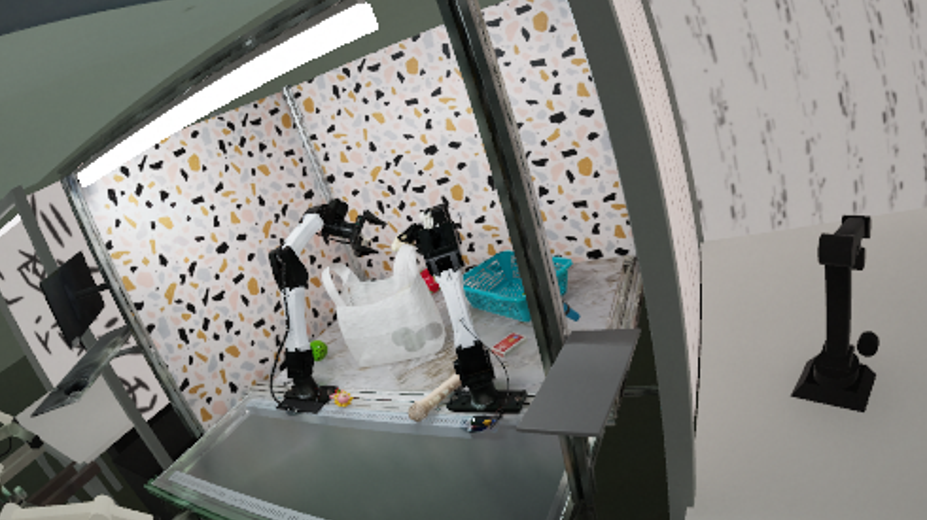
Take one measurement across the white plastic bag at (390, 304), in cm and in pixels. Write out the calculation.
Real span ≈ 29.1 cm
Edge pixels: (338, 324), (429, 291)
Apparent span = √((429 - 338)² + (324 - 291)²) = 97 px
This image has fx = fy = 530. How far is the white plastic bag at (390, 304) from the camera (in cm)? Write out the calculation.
Depth = focal length × real span / apparent span = 530 × 29.1 / 97 = 159.0 cm
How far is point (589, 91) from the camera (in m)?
1.56
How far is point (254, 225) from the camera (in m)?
1.93
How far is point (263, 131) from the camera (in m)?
2.01
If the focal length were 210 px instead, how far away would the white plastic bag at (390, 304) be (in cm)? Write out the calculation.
Depth = focal length × real span / apparent span = 210 × 29.1 / 97 = 63.0 cm
